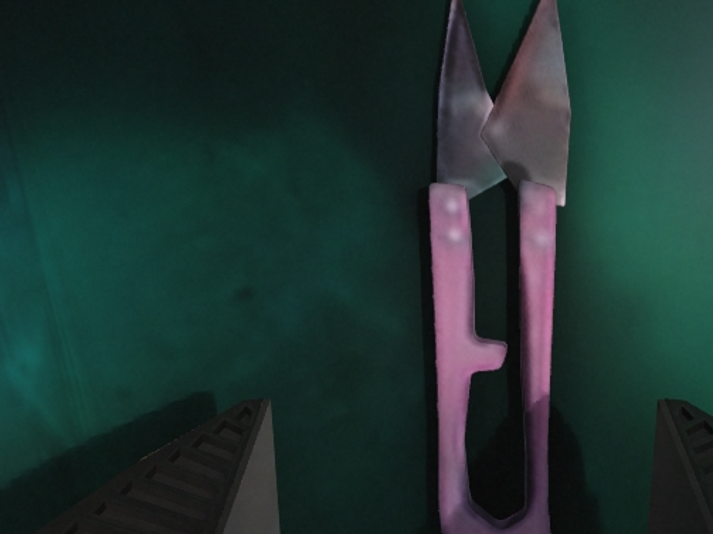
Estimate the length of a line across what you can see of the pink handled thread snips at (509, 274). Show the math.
True size ≈ 2.4 cm
Opposite edges: (432, 271), (554, 277)
Apparent size = sqrt((554 - 432)^2 + (277 - 271)^2) = 122 px
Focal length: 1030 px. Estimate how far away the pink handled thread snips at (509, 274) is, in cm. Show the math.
Depth = focal length * true size / apparent size = 1030 * 2.4 / 122 = 20.3 cm
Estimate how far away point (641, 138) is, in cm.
21.1
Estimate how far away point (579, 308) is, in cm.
21.2
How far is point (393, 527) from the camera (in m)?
0.214
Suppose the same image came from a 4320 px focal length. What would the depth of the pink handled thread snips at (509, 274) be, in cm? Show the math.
Depth = focal length * true size / apparent size = 4320 * 2.4 / 122 = 85.0 cm
